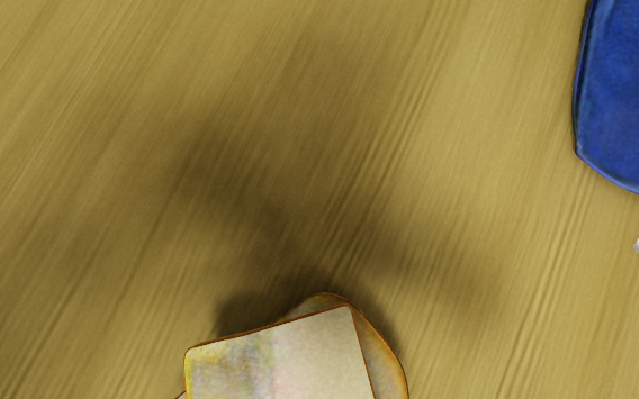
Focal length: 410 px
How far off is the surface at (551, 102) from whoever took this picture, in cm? 27.1cm
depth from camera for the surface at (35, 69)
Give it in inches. 11.9in
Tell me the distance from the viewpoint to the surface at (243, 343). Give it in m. 0.212m
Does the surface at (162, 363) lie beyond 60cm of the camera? No
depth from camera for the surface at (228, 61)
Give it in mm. 294mm
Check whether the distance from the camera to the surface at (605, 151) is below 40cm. Yes
